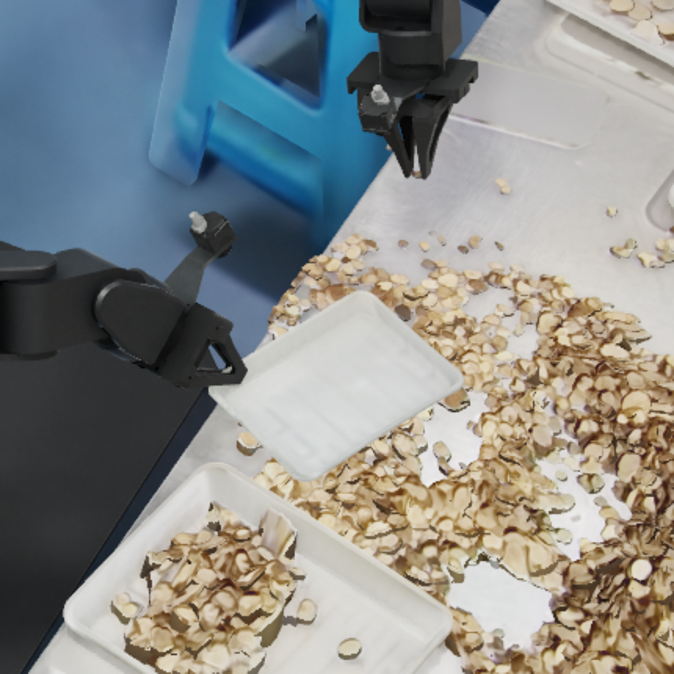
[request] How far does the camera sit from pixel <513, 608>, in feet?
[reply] 7.5 feet
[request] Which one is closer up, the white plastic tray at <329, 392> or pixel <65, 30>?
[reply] the white plastic tray at <329, 392>
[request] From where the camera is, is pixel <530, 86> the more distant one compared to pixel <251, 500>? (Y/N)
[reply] Y
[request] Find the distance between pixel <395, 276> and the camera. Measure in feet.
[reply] 8.3 feet
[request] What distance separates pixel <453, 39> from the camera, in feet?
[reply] 7.8 feet
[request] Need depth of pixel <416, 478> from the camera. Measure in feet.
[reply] 7.7 feet
